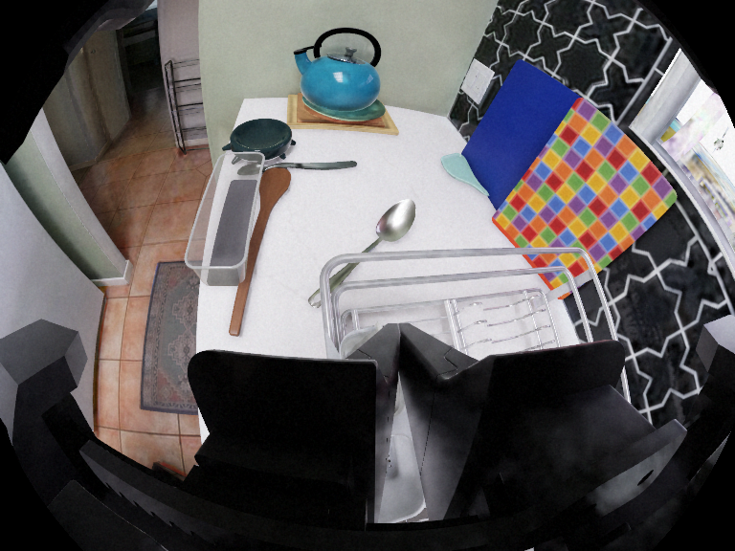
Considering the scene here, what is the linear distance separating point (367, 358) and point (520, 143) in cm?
59.3

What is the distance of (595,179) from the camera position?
0.317 meters

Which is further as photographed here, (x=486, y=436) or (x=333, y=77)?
(x=333, y=77)

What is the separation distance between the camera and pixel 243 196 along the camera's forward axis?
1.345ft

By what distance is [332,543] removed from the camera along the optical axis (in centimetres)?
1.7

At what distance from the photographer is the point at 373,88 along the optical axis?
1.722 feet

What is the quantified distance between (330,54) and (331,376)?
27.16 inches

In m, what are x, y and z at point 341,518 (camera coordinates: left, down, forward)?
(0.004, 0.033, 0.026)

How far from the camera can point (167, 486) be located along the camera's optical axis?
0.065ft

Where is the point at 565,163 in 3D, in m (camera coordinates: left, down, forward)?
(-0.336, -0.191, 0.351)

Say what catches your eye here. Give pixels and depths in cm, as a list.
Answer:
- wooden utensil (271, 178): 43.7 cm
- dark metal utensil (344, 165): 50.1 cm
- silver wire dish rack (339, 330): 25.0 cm
- multicolour checkered cutting board (610, 200): 30.8 cm
- wooden trivet (390, 125): 62.9 cm
- blue kettle (346, 88): 49.3 cm

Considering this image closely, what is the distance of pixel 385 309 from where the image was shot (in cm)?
33.3

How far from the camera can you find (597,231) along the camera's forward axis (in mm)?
346

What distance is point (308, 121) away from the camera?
0.551 m

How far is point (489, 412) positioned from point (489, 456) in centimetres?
1.0

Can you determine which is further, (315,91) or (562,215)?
(315,91)

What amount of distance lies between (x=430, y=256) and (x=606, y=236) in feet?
1.174

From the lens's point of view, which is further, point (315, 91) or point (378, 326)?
point (315, 91)
